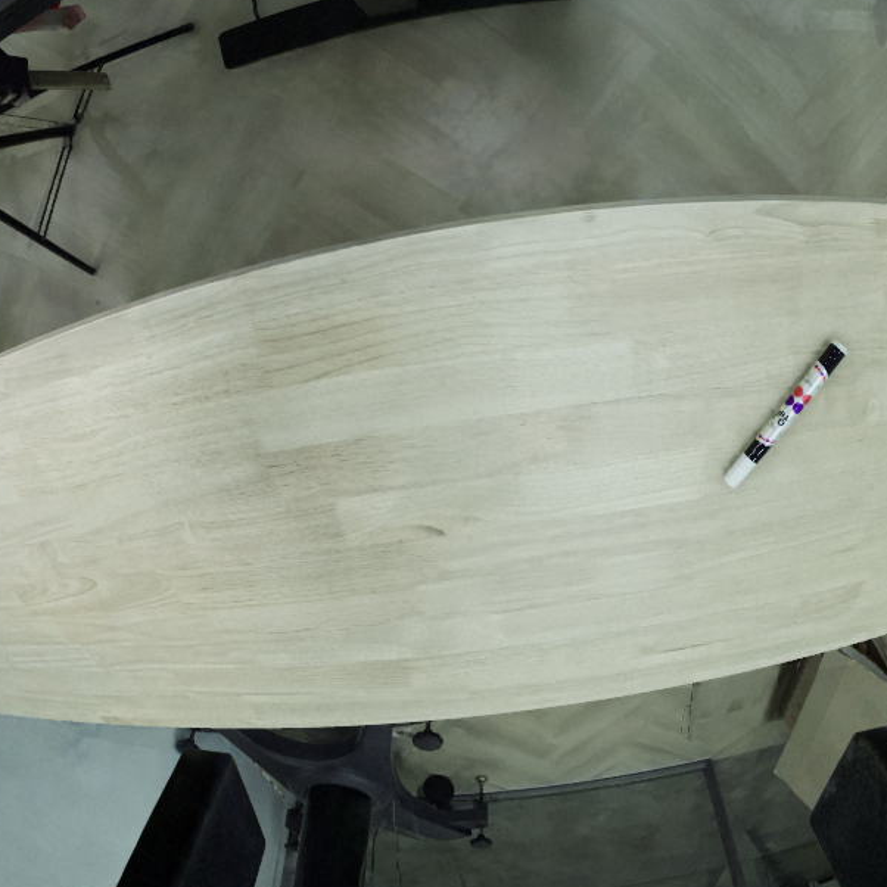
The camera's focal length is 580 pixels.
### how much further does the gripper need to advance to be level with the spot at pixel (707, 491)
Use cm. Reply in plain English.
For the fingertips to be even with the spot at pixel (707, 491), the arm must advance 36.4 cm.

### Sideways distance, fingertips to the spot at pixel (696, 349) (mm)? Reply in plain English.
The lateral shift required before the jaws line up with the spot at pixel (696, 349) is 148 mm to the right.

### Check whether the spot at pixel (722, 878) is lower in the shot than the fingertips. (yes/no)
Yes.

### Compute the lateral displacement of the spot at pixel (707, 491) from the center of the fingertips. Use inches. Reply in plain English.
To line the gripper up with the spot at pixel (707, 491), it needs to move 7.2 in to the right.

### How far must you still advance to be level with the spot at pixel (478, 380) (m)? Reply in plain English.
The fingertips would draw even with the spot at pixel (478, 380) after a forward move of 0.338 m.

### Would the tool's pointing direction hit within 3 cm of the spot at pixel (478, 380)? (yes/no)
Yes.

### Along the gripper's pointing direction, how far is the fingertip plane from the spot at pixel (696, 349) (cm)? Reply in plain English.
Depth-wise, along the approach, the spot at pixel (696, 349) lies in front of the fingers by 33.5 cm.

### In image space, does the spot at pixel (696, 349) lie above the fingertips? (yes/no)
Yes.

